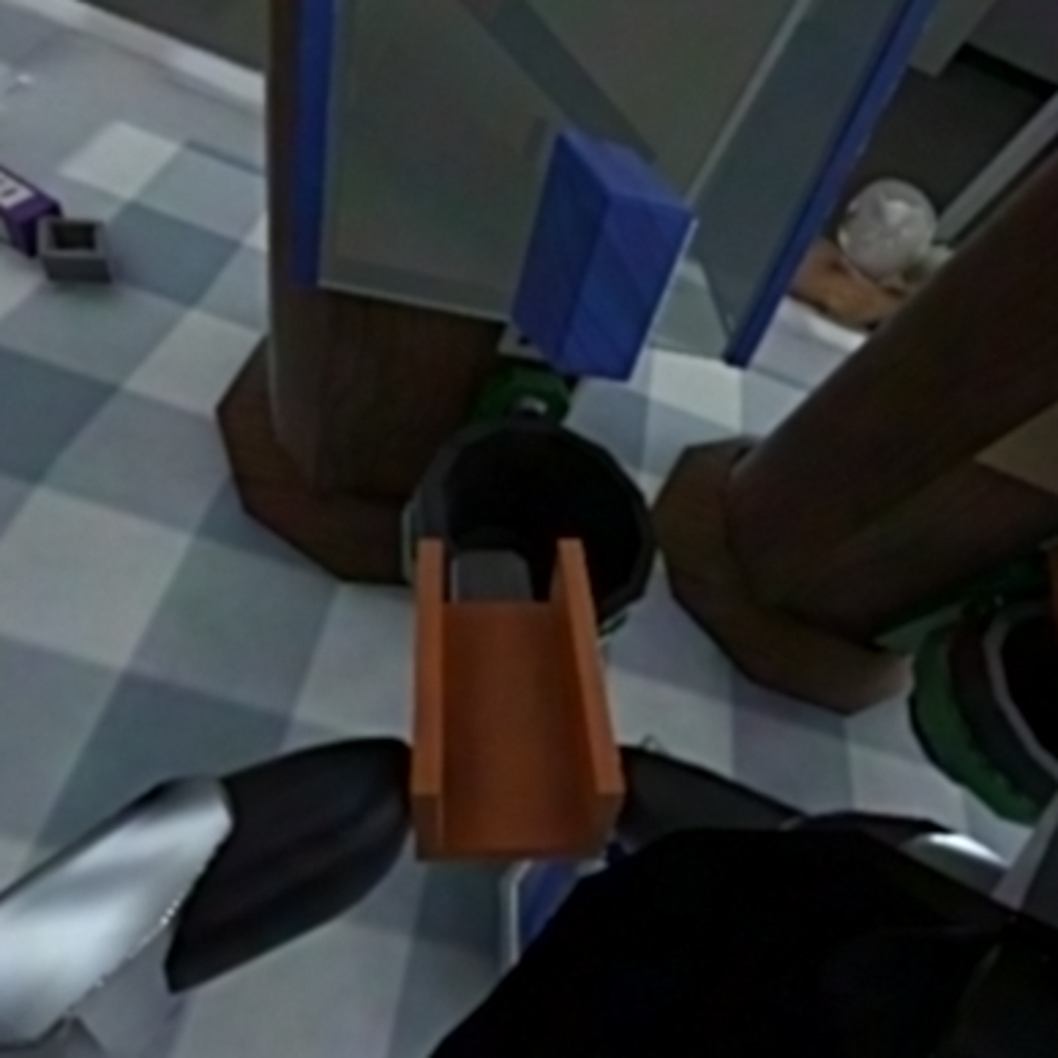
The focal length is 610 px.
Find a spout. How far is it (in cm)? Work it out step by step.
Position in the image: (541, 789)
Edge pixels: (415, 700), (607, 700)
Span in pixels = 607 - 415 = 192 px
Actual span: about 2.2 cm
Distance from the camera = focal length * actual span / span in pixels = 610 * 2.2 / 192 = 7.0 cm
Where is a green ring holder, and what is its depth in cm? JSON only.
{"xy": [516, 383], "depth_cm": 16.9}
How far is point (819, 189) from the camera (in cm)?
10.1
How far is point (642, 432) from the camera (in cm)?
31.0
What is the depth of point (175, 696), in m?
0.196
